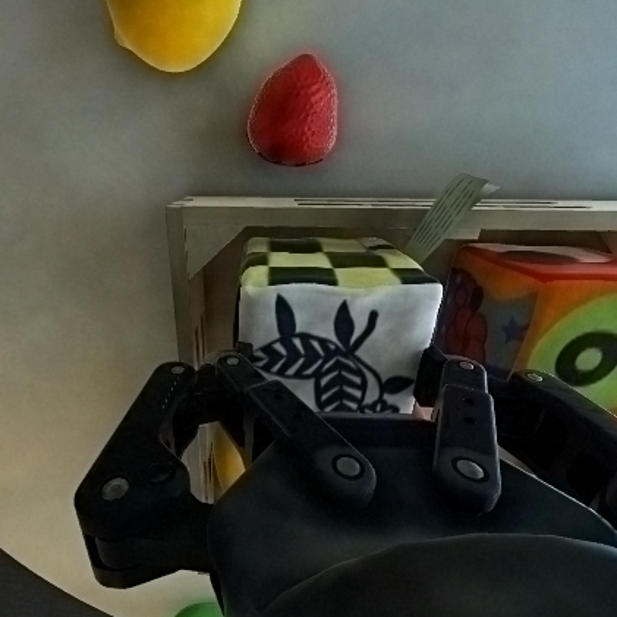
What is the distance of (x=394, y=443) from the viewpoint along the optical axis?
0.09 metres

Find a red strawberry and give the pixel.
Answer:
(305, 90)

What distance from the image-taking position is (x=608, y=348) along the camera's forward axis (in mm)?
184

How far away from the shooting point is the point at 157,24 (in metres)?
0.14

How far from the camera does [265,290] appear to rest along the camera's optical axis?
128 millimetres

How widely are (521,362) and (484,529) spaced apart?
128 millimetres

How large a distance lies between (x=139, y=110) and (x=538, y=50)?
0.21m

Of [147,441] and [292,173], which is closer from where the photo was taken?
[147,441]

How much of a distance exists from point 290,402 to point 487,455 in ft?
0.15

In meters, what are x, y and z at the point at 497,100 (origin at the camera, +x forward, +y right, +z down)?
(0.217, 0.095, -0.111)

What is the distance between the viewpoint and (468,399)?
0.10 m

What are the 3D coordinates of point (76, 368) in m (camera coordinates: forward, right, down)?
(0.235, -0.187, 0.049)

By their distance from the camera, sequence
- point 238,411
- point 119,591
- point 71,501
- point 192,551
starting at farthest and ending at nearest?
1. point 119,591
2. point 71,501
3. point 238,411
4. point 192,551

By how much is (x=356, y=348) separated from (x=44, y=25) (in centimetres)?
22.9

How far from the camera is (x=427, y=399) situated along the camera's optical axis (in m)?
0.14

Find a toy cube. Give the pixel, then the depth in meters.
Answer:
(361,346), 0.141 meters

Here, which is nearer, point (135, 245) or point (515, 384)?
point (515, 384)

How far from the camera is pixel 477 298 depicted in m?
0.21

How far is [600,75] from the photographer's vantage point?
0.22 m
